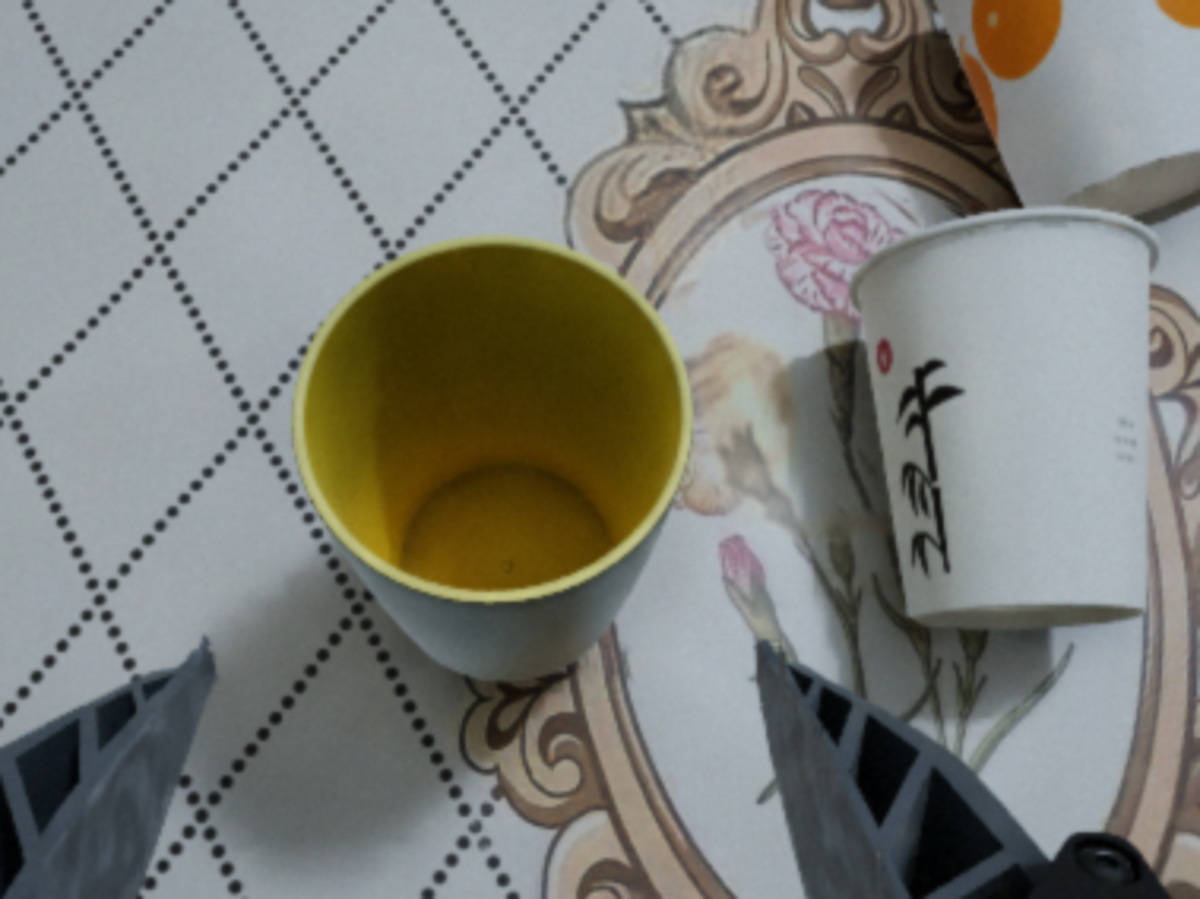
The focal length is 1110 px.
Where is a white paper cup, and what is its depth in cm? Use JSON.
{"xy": [1036, 371], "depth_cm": 24.9}
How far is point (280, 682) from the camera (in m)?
0.288
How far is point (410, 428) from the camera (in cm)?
26.3
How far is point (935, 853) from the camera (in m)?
0.132
